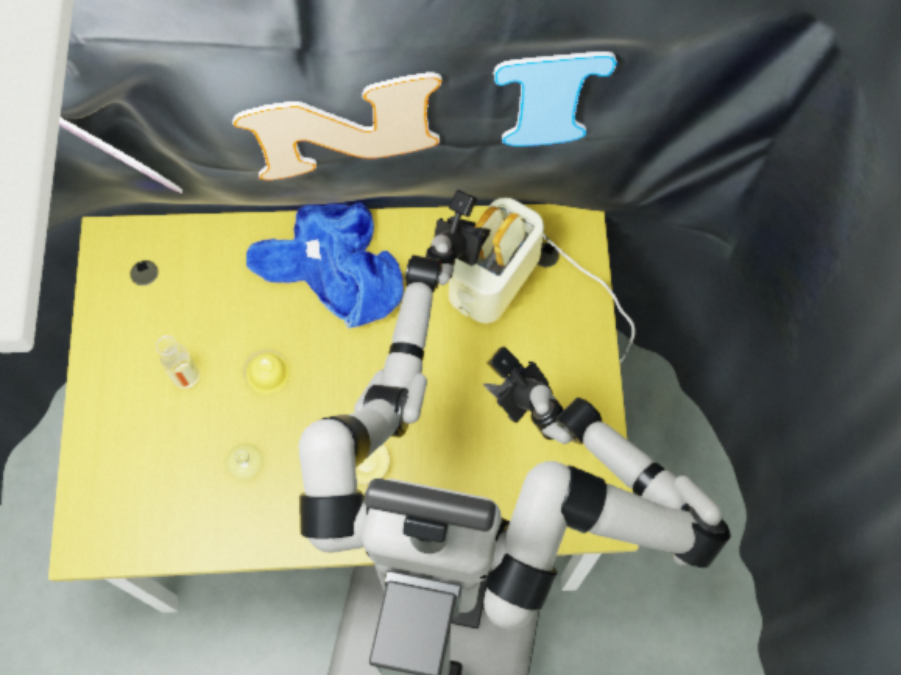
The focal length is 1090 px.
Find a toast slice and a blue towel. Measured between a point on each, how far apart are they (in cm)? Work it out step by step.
Toast slice: at (504, 243), depth ≈ 224.2 cm
Blue towel: at (359, 292), depth ≈ 230.4 cm
Gap across the image ≈ 32.3 cm
Depth gap = 230.4 - 224.2 = 6.2 cm
Distance = √(gap across the image² + depth gap²) = √(32.3² + 6.2²) = 32.9 cm
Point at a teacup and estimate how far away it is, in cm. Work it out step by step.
Pixel: (265, 371)
Edge pixels: (246, 373), (289, 373)
Size in the image = 289 - 246 = 43 px
Actual size ≈ 9.0 cm
Depth = focal length · actual size / size in the image = 1090 · 9.0 / 43 = 228.1 cm
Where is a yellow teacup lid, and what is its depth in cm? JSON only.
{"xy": [240, 468], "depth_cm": 219.7}
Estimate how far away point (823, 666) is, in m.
2.37
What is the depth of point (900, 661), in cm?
197.0
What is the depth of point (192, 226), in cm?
242.7
